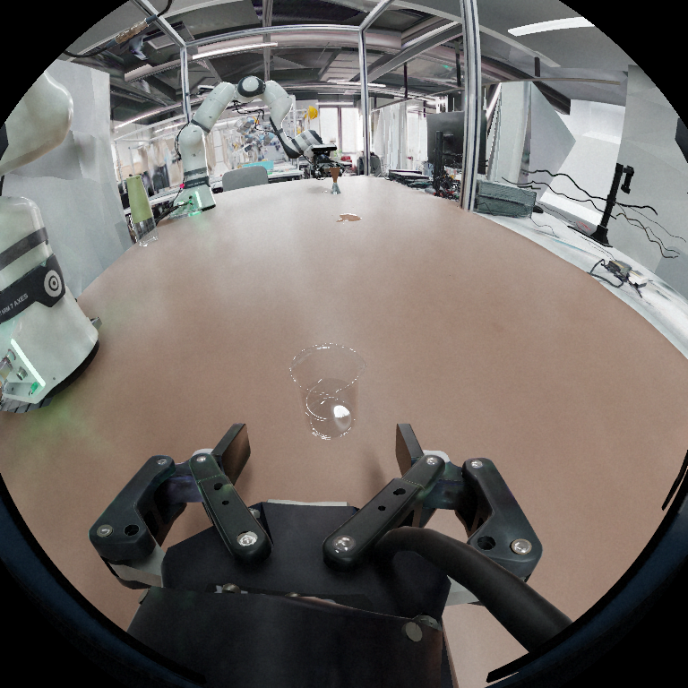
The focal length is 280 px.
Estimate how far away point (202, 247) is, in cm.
59.4
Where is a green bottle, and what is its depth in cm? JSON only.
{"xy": [142, 231], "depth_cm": 67.0}
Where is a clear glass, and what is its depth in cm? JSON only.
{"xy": [329, 364], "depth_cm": 20.8}
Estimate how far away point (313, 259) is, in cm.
47.7
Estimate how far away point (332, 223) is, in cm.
66.5
